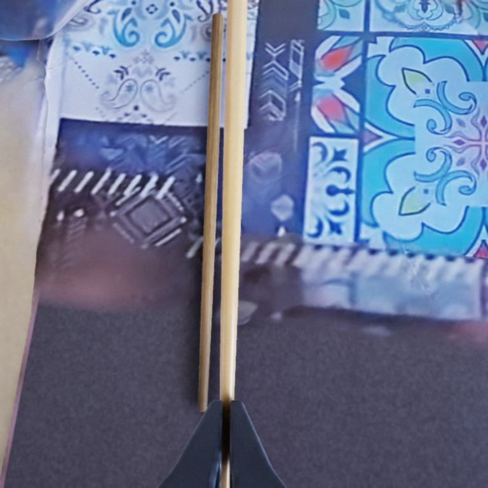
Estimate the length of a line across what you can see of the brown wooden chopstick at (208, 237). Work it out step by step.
Physical size ≈ 23.5 cm
Endpoints: (202, 411), (218, 13)
Size in pixels = √((218 - 202)² + (411 - 13)²) = 398 px
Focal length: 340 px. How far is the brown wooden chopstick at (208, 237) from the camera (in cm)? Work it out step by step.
Distance = focal length × physical size / size in pixels = 340 × 23.5 / 398 = 20.1 cm
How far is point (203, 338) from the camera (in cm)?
18.4
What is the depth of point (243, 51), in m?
0.120
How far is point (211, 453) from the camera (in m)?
0.071
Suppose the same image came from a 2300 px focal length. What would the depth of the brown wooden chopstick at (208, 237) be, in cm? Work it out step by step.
Distance = focal length × physical size / size in pixels = 2300 × 23.5 / 398 = 135.8 cm
